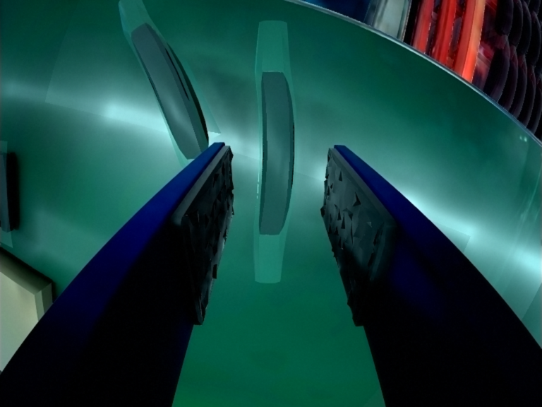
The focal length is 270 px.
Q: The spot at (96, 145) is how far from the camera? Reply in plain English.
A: Depth: 18.5 cm.
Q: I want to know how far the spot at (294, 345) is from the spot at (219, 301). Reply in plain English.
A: roughly 8.4 cm
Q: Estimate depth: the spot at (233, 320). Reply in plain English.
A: 22.0 cm from the camera.
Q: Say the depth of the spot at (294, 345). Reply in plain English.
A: Somewhere near 22.7 cm.
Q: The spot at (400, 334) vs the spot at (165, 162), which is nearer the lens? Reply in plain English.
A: The spot at (400, 334) is in front.
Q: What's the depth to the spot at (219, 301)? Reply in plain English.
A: The spot at (219, 301) sits about 21.5 cm away.
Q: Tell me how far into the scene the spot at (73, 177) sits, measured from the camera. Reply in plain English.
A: I'd say 19.1 cm.
